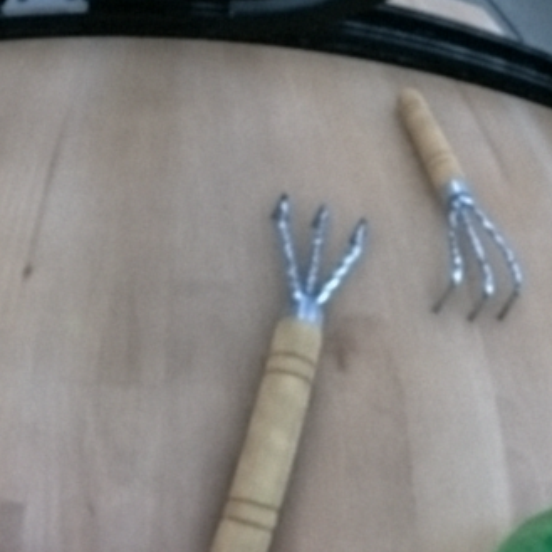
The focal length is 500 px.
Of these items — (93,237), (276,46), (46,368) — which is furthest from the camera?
(276,46)

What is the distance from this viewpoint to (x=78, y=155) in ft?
0.752

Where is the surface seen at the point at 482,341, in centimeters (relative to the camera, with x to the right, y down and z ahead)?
(9.6, 2.8, 21.9)

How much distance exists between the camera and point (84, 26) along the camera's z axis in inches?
11.36

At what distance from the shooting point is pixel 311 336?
6.80 inches

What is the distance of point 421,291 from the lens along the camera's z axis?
0.227 metres

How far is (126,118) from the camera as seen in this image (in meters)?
0.251

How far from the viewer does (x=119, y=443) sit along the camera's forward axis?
0.521 ft

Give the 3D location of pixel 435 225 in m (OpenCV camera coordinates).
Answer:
(0.083, -0.027, 0.253)

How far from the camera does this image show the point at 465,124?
318 millimetres

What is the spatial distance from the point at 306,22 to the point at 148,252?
0.658 feet

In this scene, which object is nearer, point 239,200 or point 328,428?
point 328,428

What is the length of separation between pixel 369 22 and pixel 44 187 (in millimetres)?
286

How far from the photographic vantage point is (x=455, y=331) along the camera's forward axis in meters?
0.219

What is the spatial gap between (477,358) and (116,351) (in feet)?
0.508

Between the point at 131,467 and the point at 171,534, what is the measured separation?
27 mm

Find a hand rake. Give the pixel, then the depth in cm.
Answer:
(247, 547), 13.4 cm

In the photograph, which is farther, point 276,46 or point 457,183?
point 276,46
